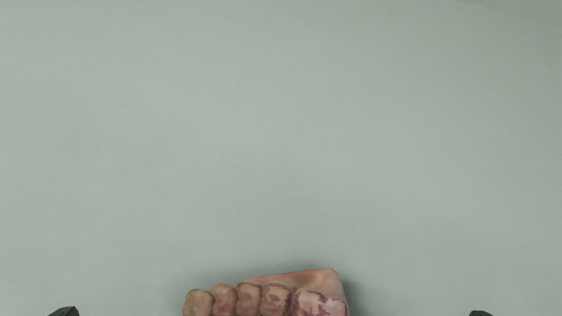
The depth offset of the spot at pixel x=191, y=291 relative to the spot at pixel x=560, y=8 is -3.2 in.
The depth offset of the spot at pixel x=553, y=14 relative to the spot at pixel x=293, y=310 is 3.4 in.
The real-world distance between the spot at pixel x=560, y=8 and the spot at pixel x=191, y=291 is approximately 8.3 in.
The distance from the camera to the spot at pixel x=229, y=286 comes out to 5.5 in.
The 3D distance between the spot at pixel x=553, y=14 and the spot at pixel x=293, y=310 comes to 7.5 in.
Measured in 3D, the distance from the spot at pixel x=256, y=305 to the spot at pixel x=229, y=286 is 0.4 in.
